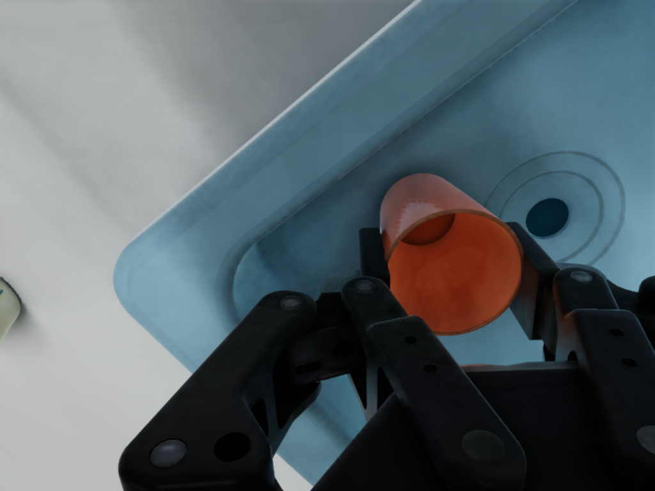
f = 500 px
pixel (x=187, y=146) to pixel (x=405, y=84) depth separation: 0.11 m
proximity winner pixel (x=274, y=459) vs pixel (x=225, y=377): pixel (x=225, y=377)
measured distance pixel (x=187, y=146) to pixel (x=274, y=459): 0.20 m
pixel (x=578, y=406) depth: 0.09 m
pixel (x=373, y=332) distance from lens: 0.10 m
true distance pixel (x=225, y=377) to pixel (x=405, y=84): 0.08 m
